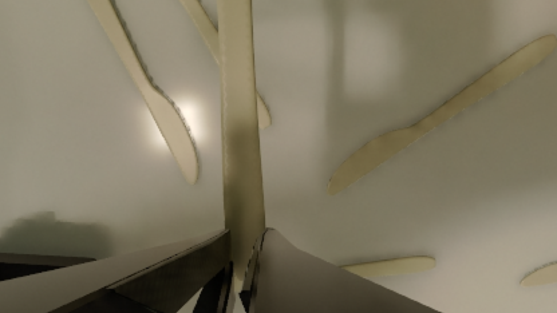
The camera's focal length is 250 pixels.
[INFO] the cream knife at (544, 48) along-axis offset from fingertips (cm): 7.8
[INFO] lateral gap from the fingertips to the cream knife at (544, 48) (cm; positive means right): +16.3
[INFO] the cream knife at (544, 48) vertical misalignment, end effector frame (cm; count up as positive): +7.8
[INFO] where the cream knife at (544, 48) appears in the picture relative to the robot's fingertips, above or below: above
